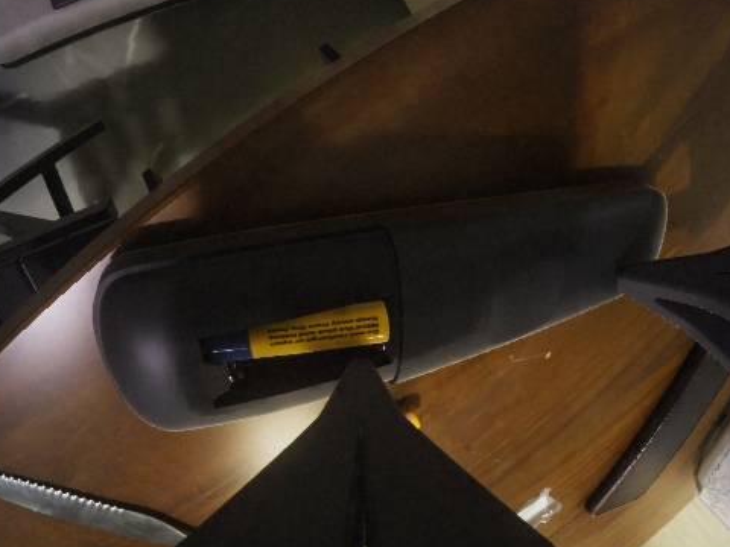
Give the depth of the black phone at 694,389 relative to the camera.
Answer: approximately 0.264 m
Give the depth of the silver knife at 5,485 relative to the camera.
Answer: approximately 0.128 m
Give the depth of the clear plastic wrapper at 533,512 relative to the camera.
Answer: approximately 0.272 m
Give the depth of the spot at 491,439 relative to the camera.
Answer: approximately 0.209 m
